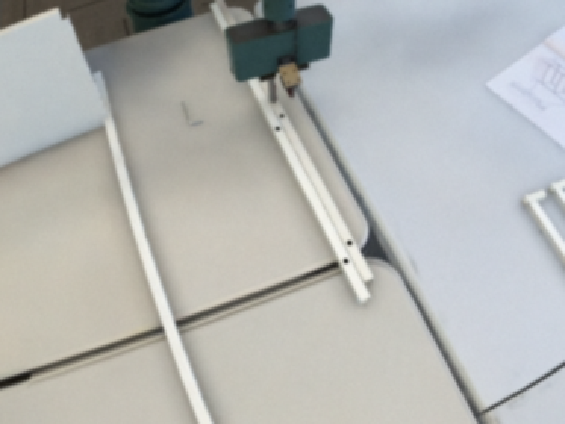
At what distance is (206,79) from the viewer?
88.8cm

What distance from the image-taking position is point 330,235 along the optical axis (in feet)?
2.31

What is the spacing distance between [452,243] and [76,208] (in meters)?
0.56

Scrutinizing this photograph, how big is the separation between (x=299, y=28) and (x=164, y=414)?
54.5 centimetres

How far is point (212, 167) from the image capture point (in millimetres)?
789

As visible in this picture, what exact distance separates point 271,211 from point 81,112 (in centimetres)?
35.8

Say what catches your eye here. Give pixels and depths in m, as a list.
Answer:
- white bar (352, 247): 0.693 m

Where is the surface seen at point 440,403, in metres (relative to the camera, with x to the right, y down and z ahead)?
(0.194, 0.240, 0.594)

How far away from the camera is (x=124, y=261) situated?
28.01 inches

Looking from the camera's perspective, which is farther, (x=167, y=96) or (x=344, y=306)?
(x=167, y=96)

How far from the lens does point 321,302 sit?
0.67 meters

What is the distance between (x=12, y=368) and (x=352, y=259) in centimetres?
49.5

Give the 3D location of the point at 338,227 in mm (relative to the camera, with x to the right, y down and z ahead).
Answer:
(77, 22, 710)

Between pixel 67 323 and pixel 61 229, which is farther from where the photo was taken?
pixel 61 229

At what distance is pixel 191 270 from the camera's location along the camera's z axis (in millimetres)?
702

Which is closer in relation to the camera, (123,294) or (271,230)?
(123,294)

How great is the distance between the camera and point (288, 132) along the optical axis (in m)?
0.80

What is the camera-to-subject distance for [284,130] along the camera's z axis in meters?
0.81
